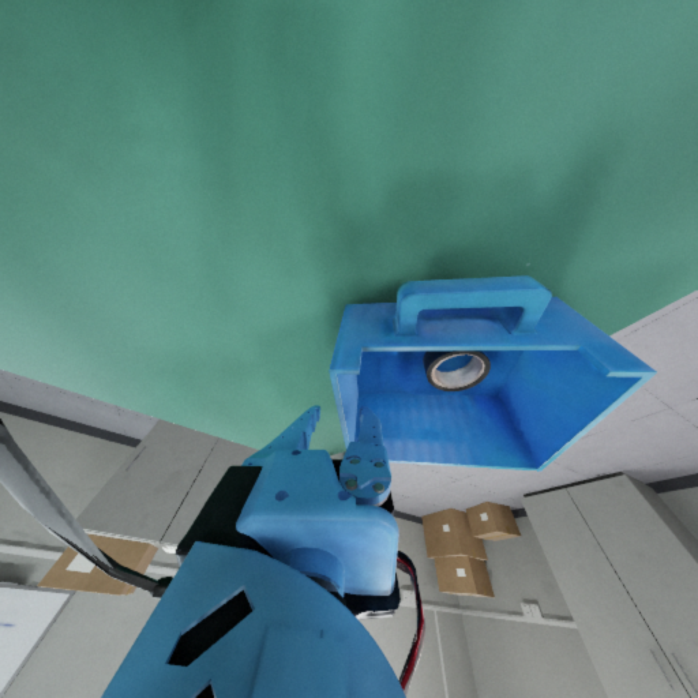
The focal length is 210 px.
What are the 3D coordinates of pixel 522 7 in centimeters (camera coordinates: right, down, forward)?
(7.1, -13.9, 8.7)

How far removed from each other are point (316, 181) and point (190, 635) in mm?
184

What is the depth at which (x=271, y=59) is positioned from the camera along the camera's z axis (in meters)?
0.101

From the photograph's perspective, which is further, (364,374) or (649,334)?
(649,334)

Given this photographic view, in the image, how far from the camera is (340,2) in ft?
0.295

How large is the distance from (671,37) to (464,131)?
7.9cm

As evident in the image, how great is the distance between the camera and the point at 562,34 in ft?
0.297

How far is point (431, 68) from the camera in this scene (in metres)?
0.099

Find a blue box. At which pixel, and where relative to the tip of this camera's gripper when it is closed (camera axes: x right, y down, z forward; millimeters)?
[563,389], offset (159, -18, -16)

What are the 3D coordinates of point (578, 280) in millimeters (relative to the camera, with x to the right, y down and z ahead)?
(164, -49, 153)

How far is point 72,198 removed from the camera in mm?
147

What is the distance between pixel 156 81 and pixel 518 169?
0.195m

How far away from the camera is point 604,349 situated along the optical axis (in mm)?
117

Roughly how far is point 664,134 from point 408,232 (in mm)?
125

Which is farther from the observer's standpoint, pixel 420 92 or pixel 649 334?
pixel 649 334

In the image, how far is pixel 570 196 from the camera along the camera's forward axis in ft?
0.408

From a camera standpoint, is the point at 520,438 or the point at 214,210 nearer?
the point at 214,210

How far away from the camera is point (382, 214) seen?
0.138 m
